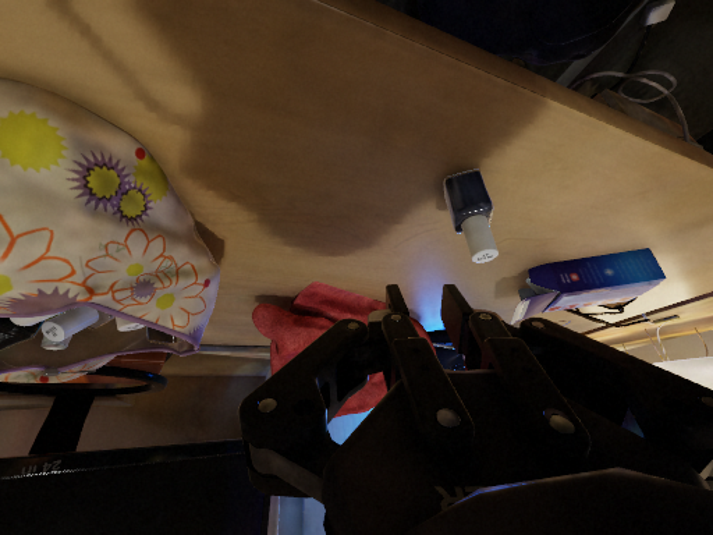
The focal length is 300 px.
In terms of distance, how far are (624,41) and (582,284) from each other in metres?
0.96

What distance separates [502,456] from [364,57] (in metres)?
0.17

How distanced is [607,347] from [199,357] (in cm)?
62.4

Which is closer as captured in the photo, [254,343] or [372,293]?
[372,293]

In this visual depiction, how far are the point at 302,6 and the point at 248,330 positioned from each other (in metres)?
0.45

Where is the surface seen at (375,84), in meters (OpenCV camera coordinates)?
(0.010, -0.097, 0.157)

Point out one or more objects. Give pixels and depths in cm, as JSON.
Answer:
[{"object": "dark nail polish", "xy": [465, 195], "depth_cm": 20.4}, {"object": "blue box", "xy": [642, 289], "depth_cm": 33.0}]

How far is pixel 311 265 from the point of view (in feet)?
1.04

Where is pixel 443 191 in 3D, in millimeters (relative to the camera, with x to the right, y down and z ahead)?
(68, -59, 232)

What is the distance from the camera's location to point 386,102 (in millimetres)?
166

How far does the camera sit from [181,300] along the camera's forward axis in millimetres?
215

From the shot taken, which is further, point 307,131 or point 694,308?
point 694,308

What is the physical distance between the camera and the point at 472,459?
6.7cm

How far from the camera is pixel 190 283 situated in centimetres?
21.4

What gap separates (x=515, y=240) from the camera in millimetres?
301

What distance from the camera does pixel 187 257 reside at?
213mm

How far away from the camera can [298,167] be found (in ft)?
0.66

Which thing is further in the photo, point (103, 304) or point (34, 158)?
point (103, 304)
